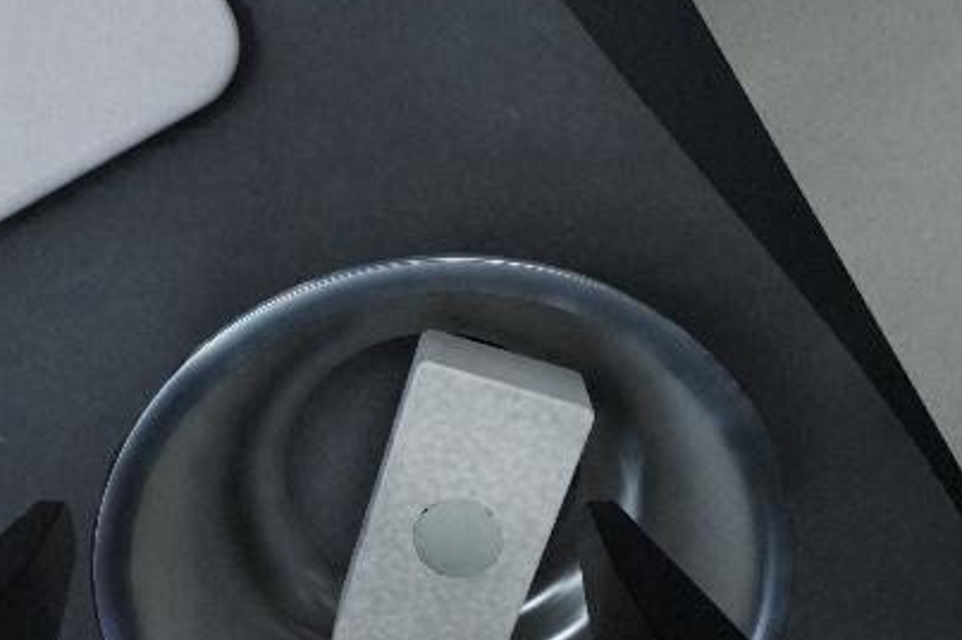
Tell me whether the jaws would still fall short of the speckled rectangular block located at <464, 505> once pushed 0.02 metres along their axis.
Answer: yep
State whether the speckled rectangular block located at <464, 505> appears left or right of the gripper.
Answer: right
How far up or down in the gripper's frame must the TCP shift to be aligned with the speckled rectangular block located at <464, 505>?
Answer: down: 0.033 metres
